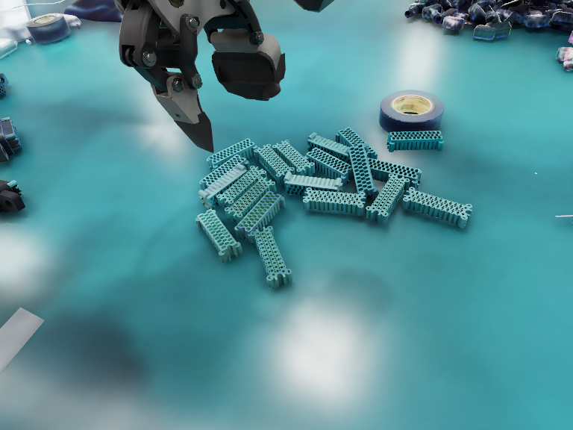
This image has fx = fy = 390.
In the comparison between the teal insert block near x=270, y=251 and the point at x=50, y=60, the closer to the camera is the teal insert block near x=270, y=251.
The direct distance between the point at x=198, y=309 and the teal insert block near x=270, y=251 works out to sixty-seven millimetres.
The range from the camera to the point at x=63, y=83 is five hundred sixty-four millimetres.
